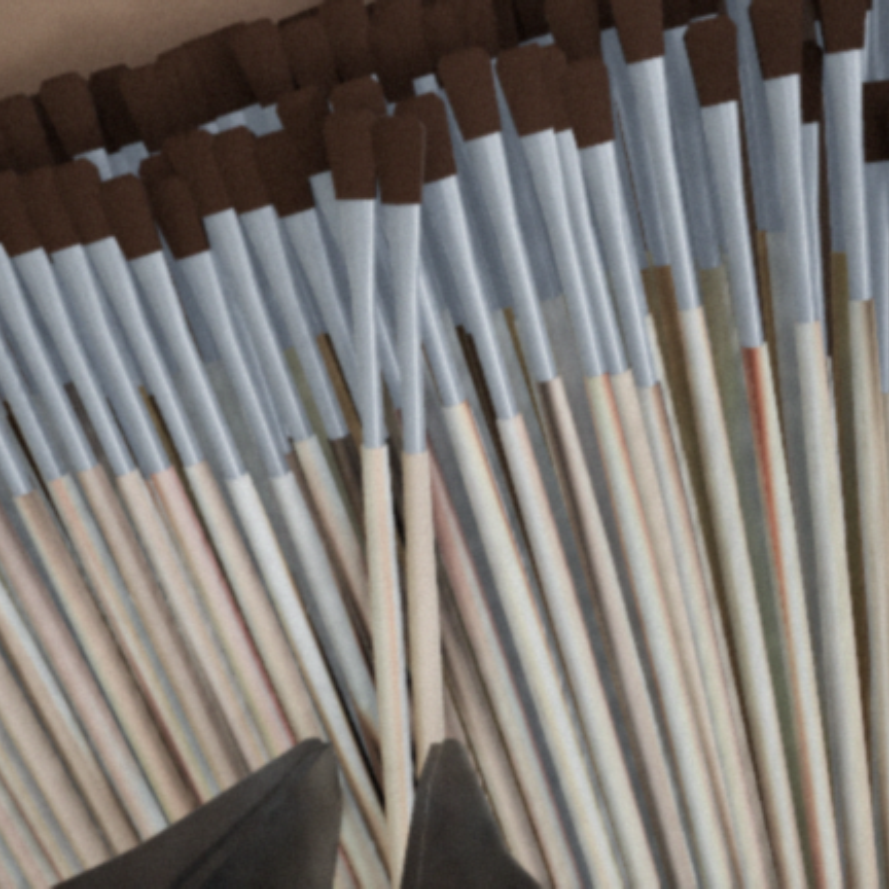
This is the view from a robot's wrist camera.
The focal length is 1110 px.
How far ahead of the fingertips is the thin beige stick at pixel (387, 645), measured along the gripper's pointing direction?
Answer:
0.033 metres
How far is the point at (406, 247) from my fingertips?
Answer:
0.060 metres
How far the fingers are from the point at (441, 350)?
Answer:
0.053 metres
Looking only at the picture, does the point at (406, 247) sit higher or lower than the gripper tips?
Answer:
higher
